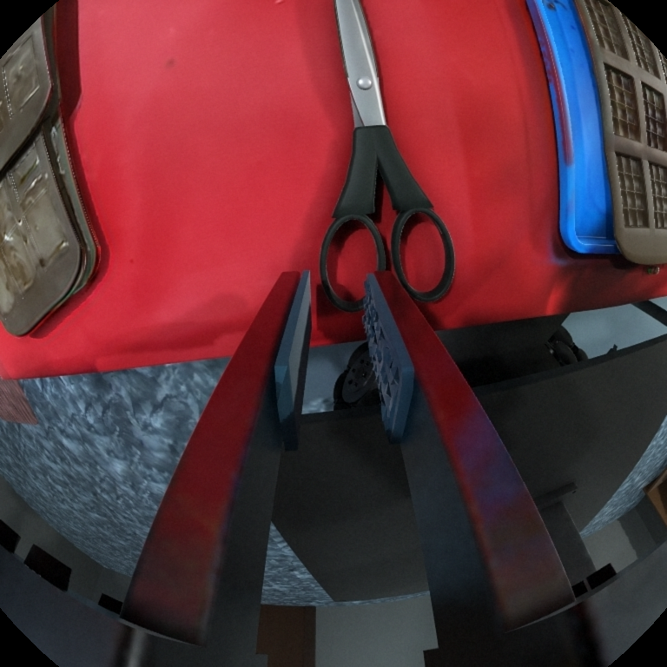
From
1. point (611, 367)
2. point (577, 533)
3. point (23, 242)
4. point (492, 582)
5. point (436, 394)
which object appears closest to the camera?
point (492, 582)

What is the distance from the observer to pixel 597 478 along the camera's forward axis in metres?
0.272

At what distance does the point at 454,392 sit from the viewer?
3.9 cm

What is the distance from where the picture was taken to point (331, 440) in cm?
19.5

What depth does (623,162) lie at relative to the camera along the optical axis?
0.077 meters

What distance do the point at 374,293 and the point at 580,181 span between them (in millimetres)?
115

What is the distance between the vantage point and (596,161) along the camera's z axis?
81 millimetres

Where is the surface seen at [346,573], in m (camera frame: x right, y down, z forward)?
(0.019, 0.354, 0.339)

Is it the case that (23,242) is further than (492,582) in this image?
Yes

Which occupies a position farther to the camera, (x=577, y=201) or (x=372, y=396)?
(x=372, y=396)

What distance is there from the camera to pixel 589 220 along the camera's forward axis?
95 mm

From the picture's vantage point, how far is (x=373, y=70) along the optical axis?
0.235 ft

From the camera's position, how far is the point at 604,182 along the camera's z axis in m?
0.085

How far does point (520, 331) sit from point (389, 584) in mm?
469

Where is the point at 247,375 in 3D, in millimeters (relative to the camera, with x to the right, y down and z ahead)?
(-13, 6, 43)

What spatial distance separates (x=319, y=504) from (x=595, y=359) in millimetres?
272

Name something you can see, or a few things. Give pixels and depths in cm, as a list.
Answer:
- black handled scissors (409,198): 9.0 cm

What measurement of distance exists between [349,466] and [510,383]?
0.134m
